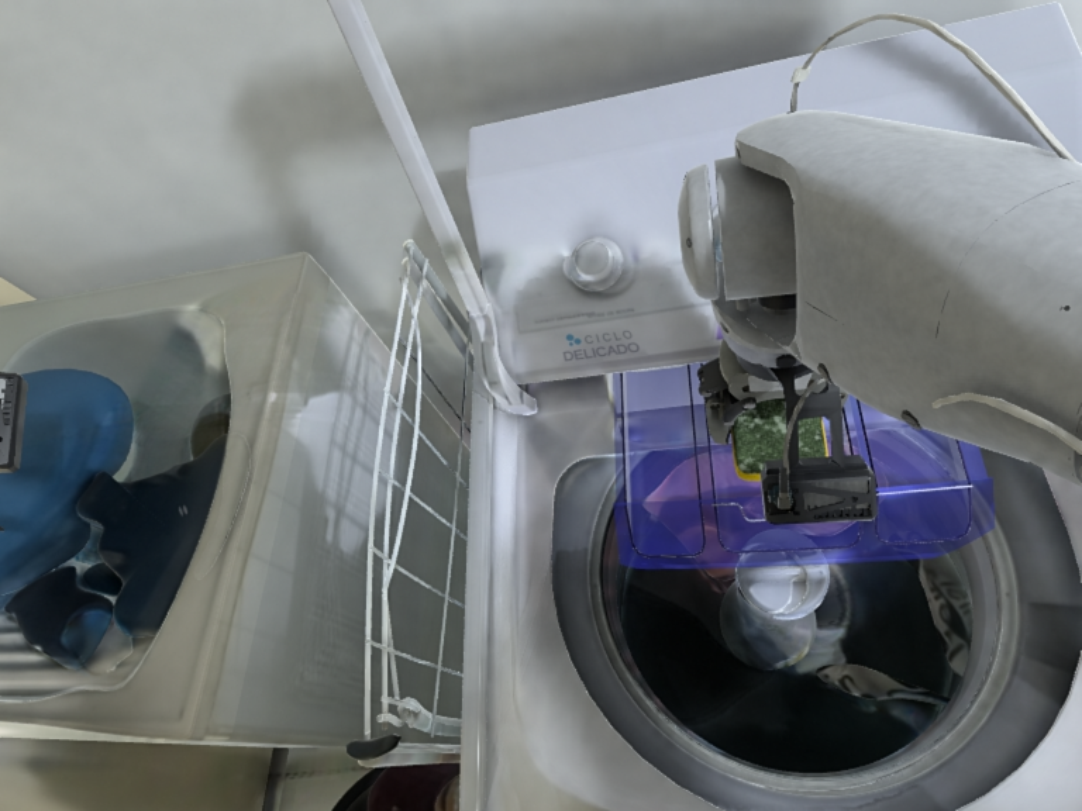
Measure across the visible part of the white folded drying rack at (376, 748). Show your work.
Actual span ~ 45.2 cm
Edge pixels: (403, 765), (425, 258)
Span in pixels = sqrt((425 - 403)**2 + (765 - 258)**2) = 507 px
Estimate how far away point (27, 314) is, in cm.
91.5
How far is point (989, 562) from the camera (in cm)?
60.5
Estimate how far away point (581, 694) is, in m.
0.583
